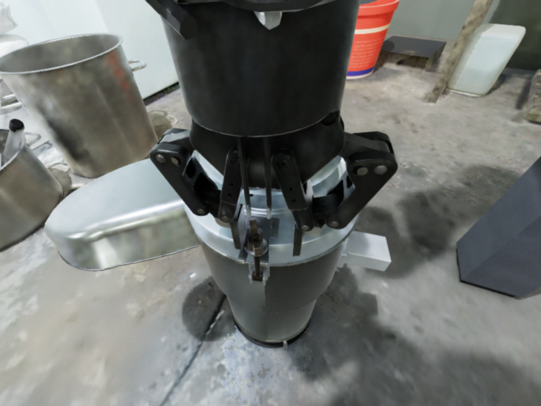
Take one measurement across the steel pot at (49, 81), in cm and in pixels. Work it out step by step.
Actual span ~ 54.9 cm
Edge pixels: (61, 37), (89, 178)
Apparent span = sqrt((89 - 61)**2 + (178 - 37)**2) = 144 px
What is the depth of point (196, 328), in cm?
58.5
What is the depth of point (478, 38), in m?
1.09
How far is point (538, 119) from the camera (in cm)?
102.0
